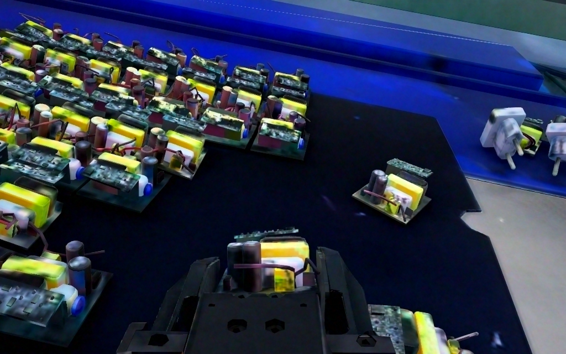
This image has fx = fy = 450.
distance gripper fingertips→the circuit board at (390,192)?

Distance is 134 millimeters.

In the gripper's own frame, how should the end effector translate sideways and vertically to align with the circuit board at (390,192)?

Go 83 millimeters right and 12 millimeters down.

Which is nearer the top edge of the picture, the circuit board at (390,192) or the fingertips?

The circuit board at (390,192) is nearer the top of the picture than the fingertips.

